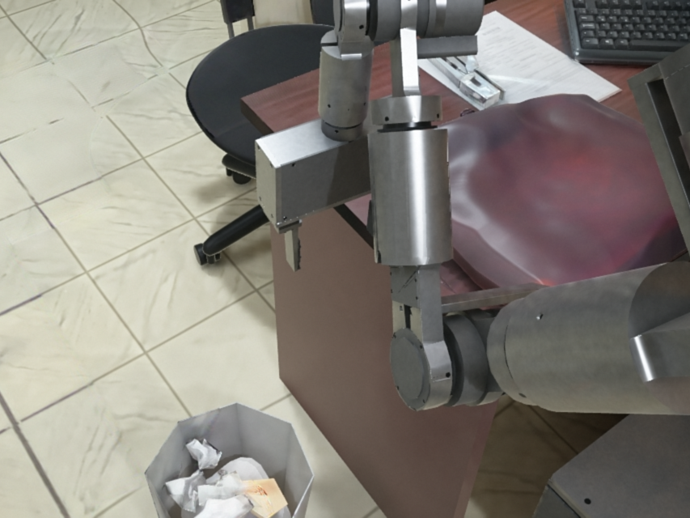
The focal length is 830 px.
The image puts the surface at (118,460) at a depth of 168 cm.
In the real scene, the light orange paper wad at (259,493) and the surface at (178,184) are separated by 110 cm, point to point.
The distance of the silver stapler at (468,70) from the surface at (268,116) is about 32 cm.
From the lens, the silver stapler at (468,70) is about 131 cm away.
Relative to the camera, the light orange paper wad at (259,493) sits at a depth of 135 cm.
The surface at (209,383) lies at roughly 181 cm from the camera.
